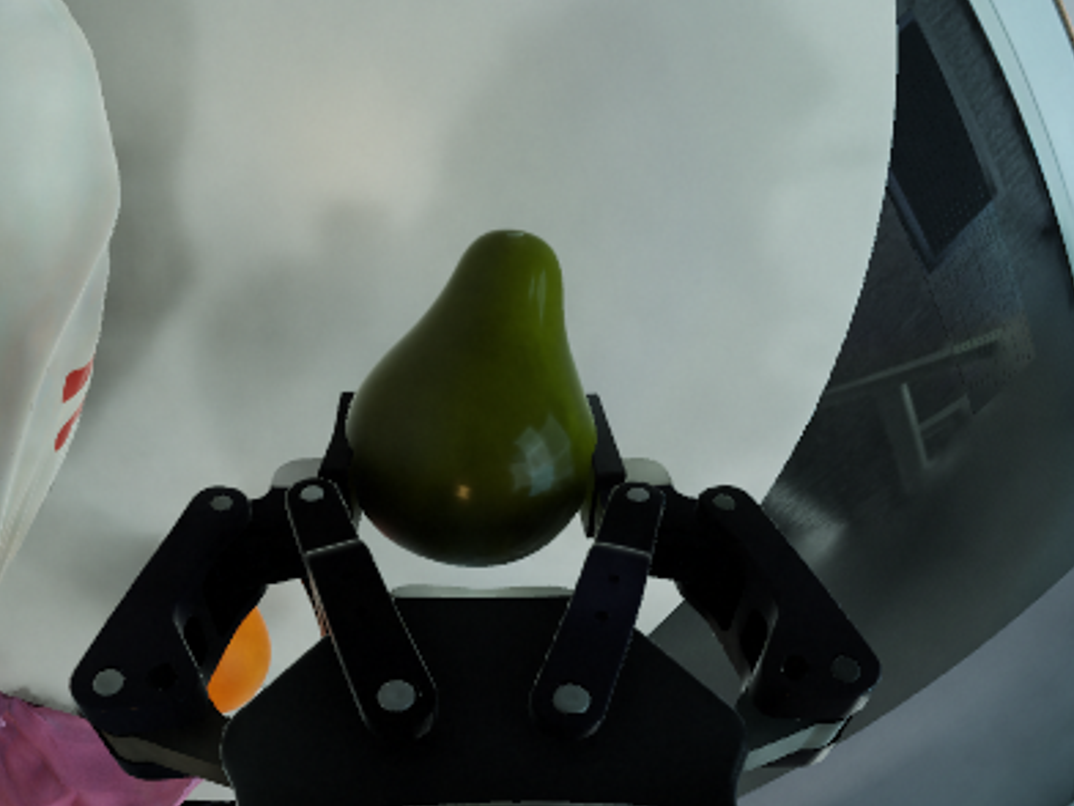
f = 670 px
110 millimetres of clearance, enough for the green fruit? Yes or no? Yes.
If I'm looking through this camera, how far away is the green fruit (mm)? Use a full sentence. In camera coordinates, the green fruit has a depth of 138 millimetres.
